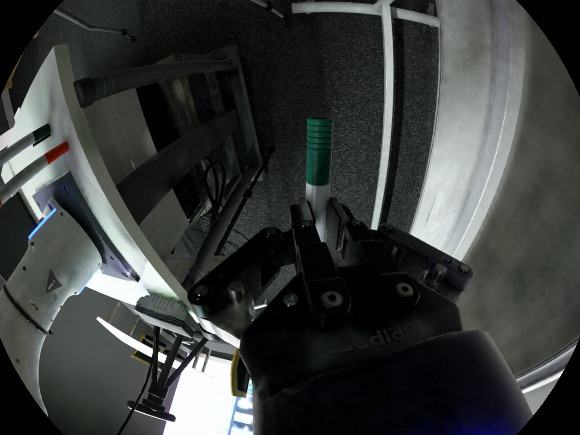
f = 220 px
| camera distance difference the spot at pixel 511,192 vs the spot at pixel 276,299 | 256 millimeters. |
| camera distance difference the grey whiteboard eraser at 154,311 vs the spot at pixel 253,305 | 265 millimeters. |
| camera distance difference the spot at pixel 151,150 vs the spot at pixel 325,218 | 319 millimeters. |
| camera distance difference the spot at pixel 170,28 vs the spot at pixel 261,240 | 463 millimeters. |
| the grey whiteboard eraser at 154,311 distance from the spot at pixel 253,305 | 400 millimeters. |
